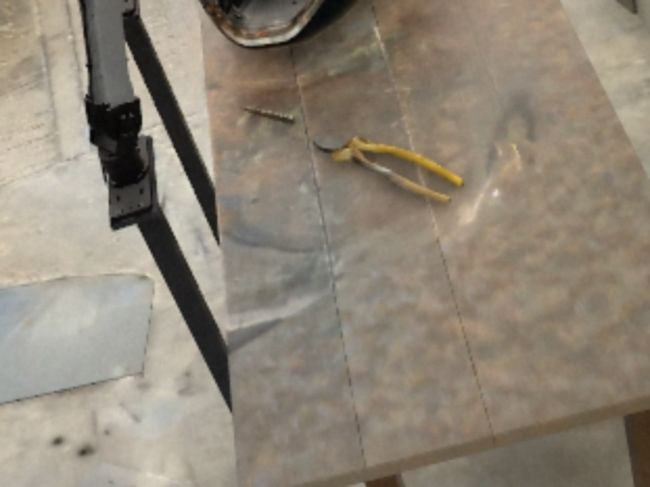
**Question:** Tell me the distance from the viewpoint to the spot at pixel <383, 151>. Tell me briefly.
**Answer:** 192 cm or so.

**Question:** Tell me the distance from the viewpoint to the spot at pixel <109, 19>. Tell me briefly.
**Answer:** 187 cm or so.

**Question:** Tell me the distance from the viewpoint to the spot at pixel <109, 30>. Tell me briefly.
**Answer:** 187 cm or so.

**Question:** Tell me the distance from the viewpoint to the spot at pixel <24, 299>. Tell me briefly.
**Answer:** 320 cm or so.

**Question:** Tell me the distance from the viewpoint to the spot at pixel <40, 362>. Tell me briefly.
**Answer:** 301 cm or so.

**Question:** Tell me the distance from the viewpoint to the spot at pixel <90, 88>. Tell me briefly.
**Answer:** 192 cm or so.

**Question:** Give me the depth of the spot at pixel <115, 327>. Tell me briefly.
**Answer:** About 303 cm from the camera.

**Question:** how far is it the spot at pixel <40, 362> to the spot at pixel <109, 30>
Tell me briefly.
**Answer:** That's roughly 134 cm.

